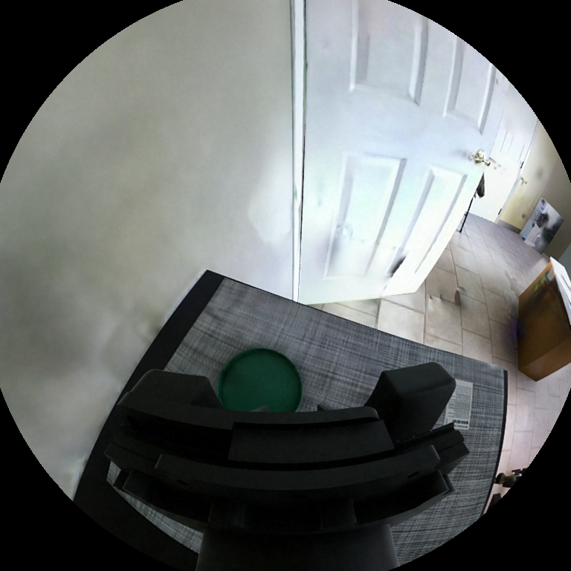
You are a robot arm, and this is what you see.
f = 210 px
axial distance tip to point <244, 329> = 10.4 centimetres.
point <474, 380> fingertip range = 24.5 centimetres.
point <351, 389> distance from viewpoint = 19.0 centimetres.
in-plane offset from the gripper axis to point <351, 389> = Right: 6.1 centimetres, then down: 2.8 centimetres.
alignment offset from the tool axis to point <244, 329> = Left: 5.5 centimetres, then up: 1.3 centimetres.
